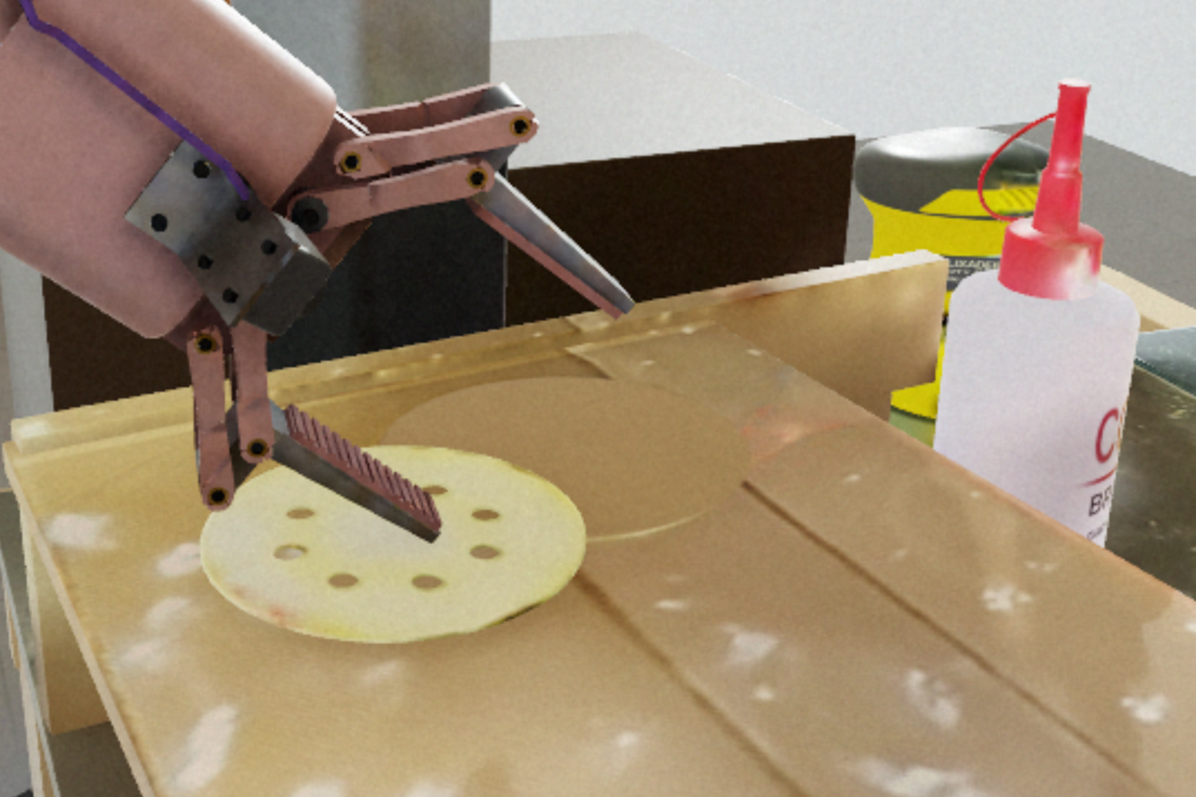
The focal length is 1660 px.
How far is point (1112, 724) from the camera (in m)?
0.42
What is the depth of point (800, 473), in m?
0.55
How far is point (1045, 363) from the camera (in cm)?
53.3
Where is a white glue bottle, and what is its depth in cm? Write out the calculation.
Pixel: (1065, 401)
Opposite edges: (940, 388), (1124, 417)
Size in pixels = sqrt((1124 - 940)**2 + (417 - 388)**2) = 186 px
True size ~ 5.9 cm
Distance = focal length * true size / size in pixels = 1660 * 5.9 / 186 = 52.7 cm
